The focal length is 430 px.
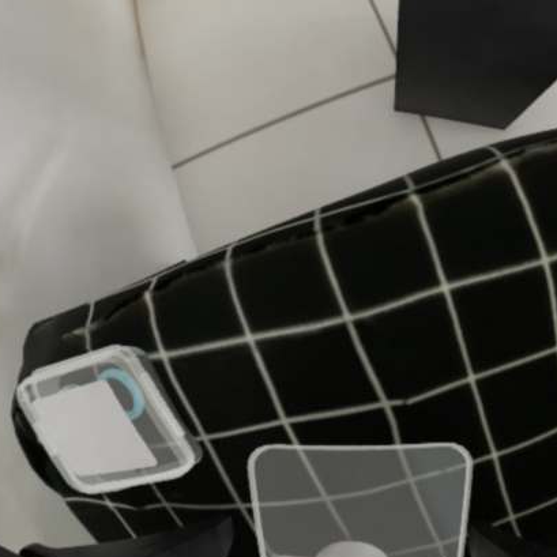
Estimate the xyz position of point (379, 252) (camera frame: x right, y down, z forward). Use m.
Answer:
(0.032, -0.008, 0.134)

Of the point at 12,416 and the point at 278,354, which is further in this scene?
the point at 12,416

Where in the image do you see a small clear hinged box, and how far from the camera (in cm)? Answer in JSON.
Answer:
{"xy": [97, 421], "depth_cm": 14.6}

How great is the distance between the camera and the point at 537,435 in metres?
0.135

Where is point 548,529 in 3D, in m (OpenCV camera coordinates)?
(0.106, 0.112, 0.139)

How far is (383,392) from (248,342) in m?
0.049

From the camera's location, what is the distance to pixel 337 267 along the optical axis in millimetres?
138

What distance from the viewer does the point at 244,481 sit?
16.1 centimetres

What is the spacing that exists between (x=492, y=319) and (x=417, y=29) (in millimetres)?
240

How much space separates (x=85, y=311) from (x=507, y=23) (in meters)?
0.295

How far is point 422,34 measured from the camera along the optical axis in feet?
0.896

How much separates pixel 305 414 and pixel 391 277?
0.194 feet

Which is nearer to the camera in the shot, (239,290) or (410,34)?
(239,290)

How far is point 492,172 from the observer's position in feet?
0.411

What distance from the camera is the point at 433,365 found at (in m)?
0.138

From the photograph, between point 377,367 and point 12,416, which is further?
point 12,416

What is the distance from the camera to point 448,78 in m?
0.343

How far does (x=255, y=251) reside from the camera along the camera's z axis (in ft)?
0.481

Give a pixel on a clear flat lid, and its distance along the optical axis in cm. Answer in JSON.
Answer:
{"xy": [323, 530], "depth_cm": 15.3}
